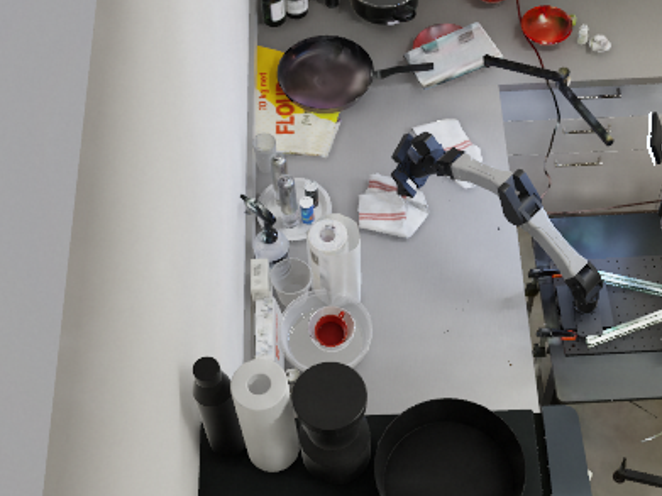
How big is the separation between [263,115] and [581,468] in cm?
189.8

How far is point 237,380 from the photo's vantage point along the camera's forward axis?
6.833ft

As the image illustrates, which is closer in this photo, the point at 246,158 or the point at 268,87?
the point at 246,158

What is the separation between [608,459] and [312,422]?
2337 mm

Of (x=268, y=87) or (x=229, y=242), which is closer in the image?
(x=229, y=242)

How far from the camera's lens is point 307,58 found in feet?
12.971

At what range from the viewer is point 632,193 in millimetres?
4444

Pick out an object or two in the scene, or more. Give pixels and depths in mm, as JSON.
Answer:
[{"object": "flat white board", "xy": [474, 41], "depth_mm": 3903}, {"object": "round black pan", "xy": [473, 469], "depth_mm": 2263}, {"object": "dark pan", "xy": [305, 73], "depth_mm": 3920}]

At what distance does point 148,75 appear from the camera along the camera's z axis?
1908 millimetres

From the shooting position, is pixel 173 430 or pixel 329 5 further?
pixel 329 5

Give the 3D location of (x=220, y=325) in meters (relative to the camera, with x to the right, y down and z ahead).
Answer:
(-0.254, 0.180, 2.765)

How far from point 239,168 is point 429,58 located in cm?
84.4

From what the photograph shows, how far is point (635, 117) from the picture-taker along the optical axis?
4.068 meters

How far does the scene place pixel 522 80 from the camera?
12.718 ft

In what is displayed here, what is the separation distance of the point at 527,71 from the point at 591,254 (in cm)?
56.6

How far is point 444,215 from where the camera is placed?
11.824ft

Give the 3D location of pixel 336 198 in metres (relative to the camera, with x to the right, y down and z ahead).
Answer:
(0.015, -0.149, 3.653)

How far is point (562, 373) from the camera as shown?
10.678 ft
